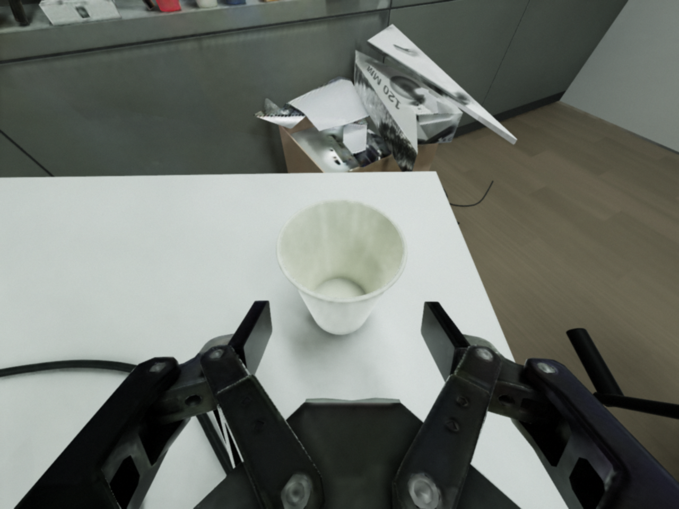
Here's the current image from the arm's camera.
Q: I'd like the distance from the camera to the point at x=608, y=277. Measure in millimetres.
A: 1131
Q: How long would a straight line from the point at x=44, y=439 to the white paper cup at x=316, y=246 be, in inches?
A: 10.3
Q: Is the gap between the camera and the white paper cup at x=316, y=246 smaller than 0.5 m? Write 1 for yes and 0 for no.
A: 1
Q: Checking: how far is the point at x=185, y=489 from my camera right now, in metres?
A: 0.174
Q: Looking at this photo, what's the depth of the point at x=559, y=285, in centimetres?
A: 110.4
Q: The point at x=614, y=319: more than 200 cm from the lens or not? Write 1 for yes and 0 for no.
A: 0
